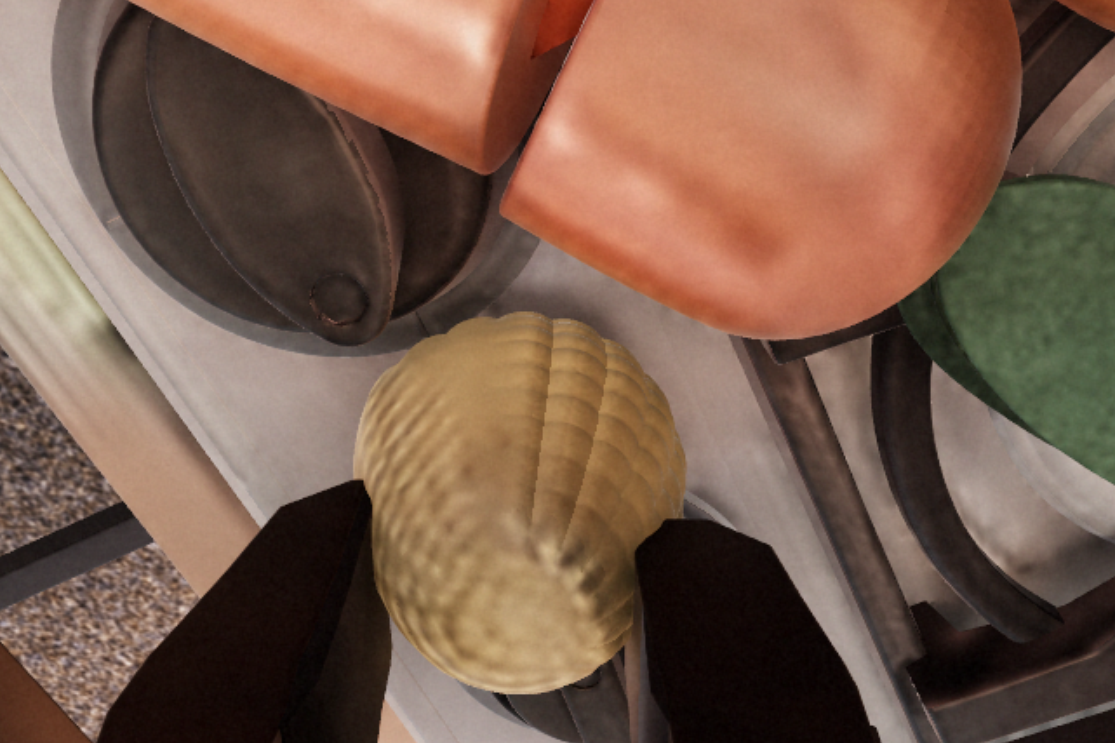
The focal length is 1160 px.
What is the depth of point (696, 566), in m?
0.10
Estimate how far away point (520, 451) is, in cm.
10.6
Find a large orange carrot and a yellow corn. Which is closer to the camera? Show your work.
Large orange carrot: pixel (853, 167), depth ≈ 8.1 cm
Yellow corn: pixel (550, 502), depth ≈ 10.3 cm
Depths: 8.1 < 10.3
Answer: large orange carrot
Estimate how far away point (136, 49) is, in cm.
11.8
